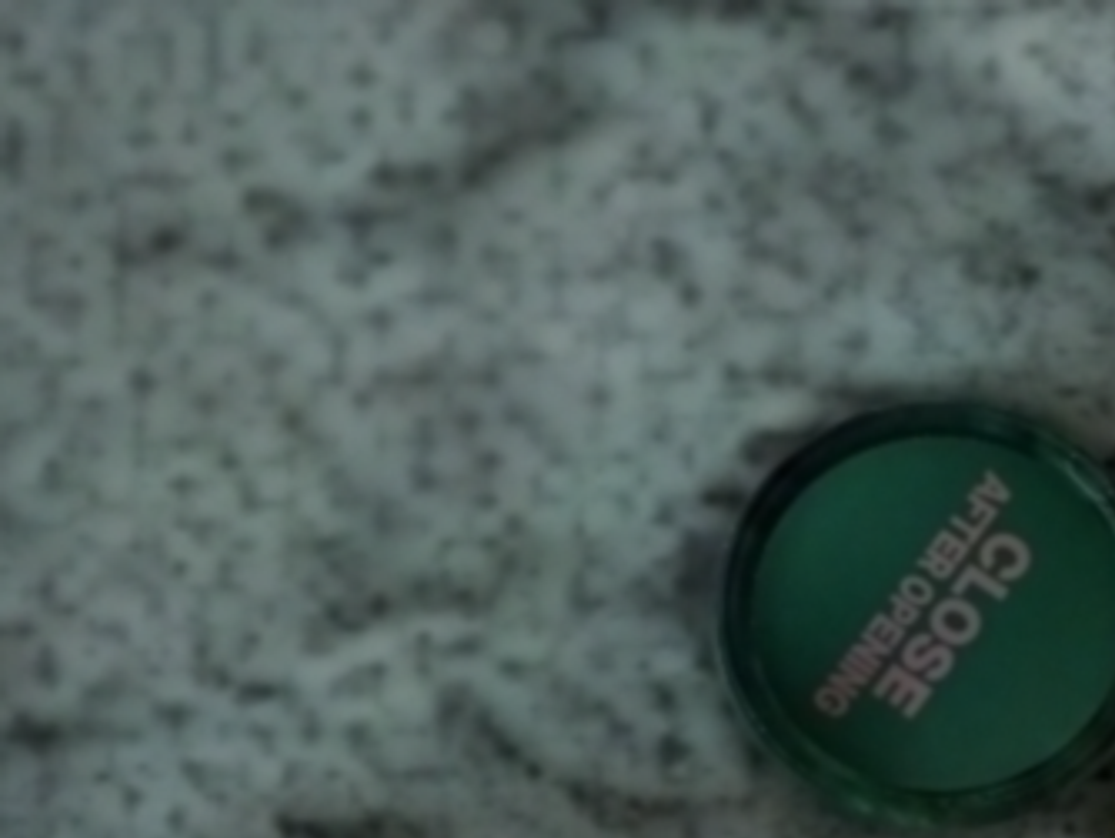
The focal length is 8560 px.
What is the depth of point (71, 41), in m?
1.69
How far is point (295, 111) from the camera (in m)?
1.69
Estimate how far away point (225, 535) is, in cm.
165.9
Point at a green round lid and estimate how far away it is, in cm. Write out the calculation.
Position in the image: (959, 702)
Edges: (939, 400), (939, 831)
Apparent span = 831 - 400 = 431 px
Real span ≈ 8.8 cm
Depth = focal length · real span / apparent span = 8560 · 8.8 / 431 = 174.8 cm
